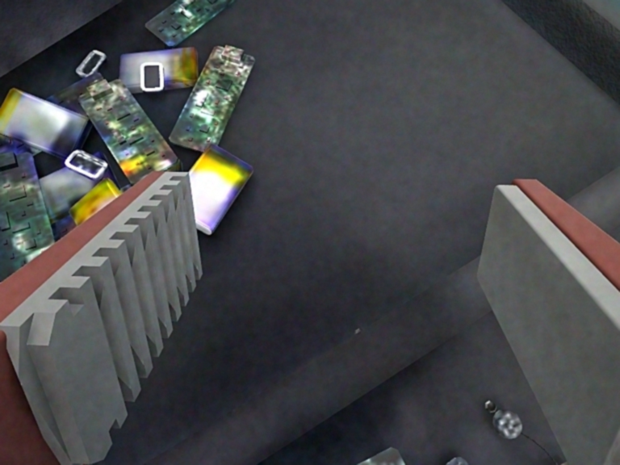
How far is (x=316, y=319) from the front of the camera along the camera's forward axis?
0.145 meters

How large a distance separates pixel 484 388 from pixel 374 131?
10.0 centimetres

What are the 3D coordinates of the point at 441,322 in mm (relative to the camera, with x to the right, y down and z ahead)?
(36, 25, 121)

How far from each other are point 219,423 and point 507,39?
189 millimetres

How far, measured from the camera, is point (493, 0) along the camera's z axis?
0.201 meters

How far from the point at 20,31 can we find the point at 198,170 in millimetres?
79

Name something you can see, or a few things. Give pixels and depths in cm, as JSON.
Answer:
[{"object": "circuit board", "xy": [131, 147], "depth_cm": 16.0}]

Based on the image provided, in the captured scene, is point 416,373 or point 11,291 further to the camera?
point 416,373

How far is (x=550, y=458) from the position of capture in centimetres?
12.8

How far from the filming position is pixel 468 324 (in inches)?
4.76

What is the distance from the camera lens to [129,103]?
0.560 feet

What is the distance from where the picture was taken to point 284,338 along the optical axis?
5.64 inches

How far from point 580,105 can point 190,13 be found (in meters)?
0.171

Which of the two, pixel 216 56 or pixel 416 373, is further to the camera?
pixel 216 56

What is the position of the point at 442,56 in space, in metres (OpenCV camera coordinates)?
(0.057, -0.075, 0.188)

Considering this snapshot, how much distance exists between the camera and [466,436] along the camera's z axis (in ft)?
0.428

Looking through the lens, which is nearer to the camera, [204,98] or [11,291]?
[11,291]

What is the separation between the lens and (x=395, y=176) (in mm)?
166
